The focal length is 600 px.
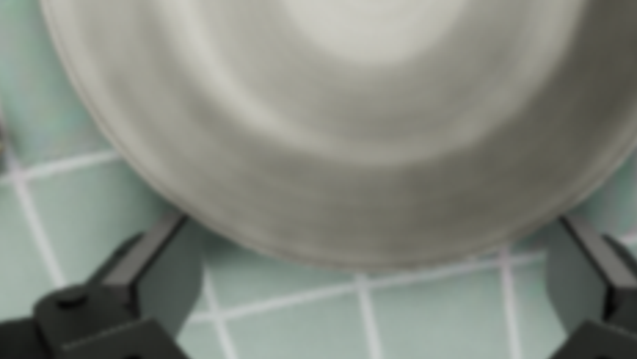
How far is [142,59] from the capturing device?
13.9 cm

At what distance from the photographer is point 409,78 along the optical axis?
141 mm

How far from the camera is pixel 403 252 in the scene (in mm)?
143

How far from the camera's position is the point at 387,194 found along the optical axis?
0.15 m

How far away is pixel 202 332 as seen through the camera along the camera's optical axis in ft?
0.56

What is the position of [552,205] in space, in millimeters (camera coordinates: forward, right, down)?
(135, 55, 6)

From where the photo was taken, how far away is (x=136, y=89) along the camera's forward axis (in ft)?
0.46

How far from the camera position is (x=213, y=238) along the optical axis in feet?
0.53

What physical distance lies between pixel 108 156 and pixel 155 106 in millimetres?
23

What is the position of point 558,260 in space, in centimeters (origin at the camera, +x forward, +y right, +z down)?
(13.5, 5.6, 1.9)

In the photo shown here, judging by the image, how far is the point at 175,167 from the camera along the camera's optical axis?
0.14 metres

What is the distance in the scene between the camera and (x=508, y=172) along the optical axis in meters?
0.14

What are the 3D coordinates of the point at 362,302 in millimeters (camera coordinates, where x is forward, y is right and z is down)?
(164, 13, 33)
